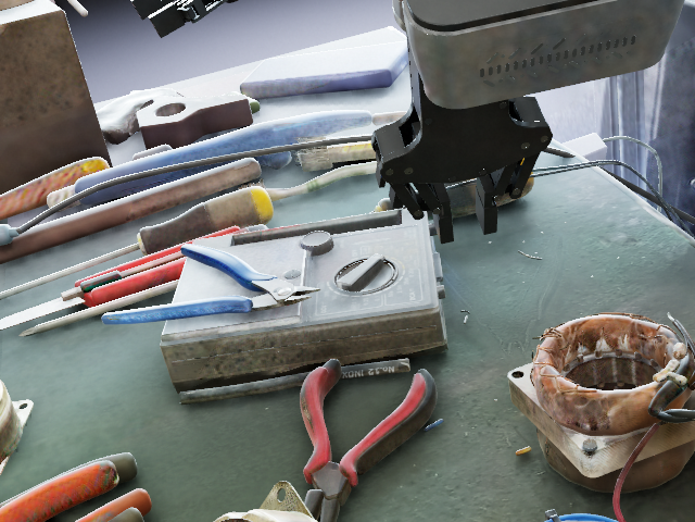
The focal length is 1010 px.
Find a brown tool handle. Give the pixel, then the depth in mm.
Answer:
(105, 219), 789 mm

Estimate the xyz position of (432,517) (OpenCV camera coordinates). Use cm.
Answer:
(3.9, 11.6, 45.6)

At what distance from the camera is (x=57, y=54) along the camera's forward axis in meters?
0.834

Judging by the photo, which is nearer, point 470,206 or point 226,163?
point 470,206

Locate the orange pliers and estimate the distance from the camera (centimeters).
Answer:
(39, 508), 49.1 centimeters

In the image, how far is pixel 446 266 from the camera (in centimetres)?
65.2

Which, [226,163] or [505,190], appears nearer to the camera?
[505,190]

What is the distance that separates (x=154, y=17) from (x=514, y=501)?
1.563 ft

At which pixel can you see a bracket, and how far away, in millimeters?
(200, 119), 938 millimeters

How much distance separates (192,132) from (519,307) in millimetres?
442

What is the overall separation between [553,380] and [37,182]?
55.9cm

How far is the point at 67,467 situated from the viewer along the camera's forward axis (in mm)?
537

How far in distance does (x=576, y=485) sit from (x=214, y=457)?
0.606 feet

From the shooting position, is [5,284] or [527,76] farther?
[5,284]

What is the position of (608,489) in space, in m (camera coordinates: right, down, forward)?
(0.116, 0.101, 0.445)

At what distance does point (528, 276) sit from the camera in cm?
62.3

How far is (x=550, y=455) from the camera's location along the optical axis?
46.0 centimetres

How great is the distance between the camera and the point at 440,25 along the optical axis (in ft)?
1.087

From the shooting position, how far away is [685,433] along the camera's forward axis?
435 millimetres

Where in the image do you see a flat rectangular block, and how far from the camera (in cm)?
(321, 65), 101.0 cm

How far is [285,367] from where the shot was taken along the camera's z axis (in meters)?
0.559

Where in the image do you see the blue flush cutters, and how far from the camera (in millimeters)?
(250, 277), 581 millimeters
